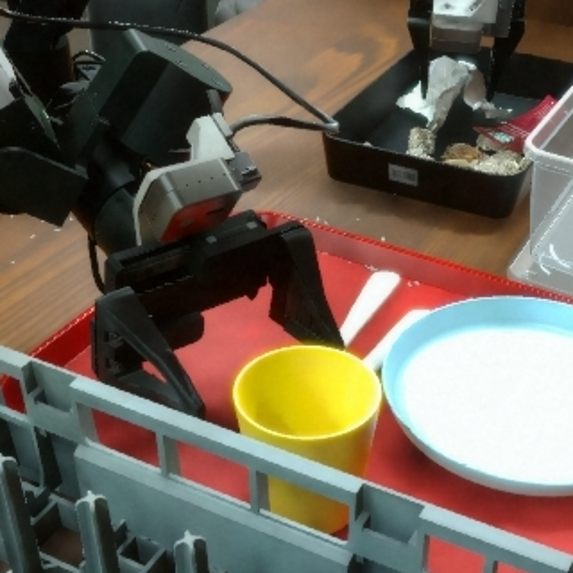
distance from camera to the white utensil seen at (x=371, y=301) (millimetres) = 733
distance from the white paper napkin seen at (x=439, y=86) to the white utensil seen at (x=371, y=301) (millimetres) = 329
the point at (x=410, y=219) depth (from camera) (millimetres) = 851
the white paper napkin seen at (x=439, y=86) observed depth (millimetres) = 980
farther object (the point at (x=289, y=486) | the light blue plate seen at (x=459, y=387)) = light blue plate seen at (x=459, y=387)
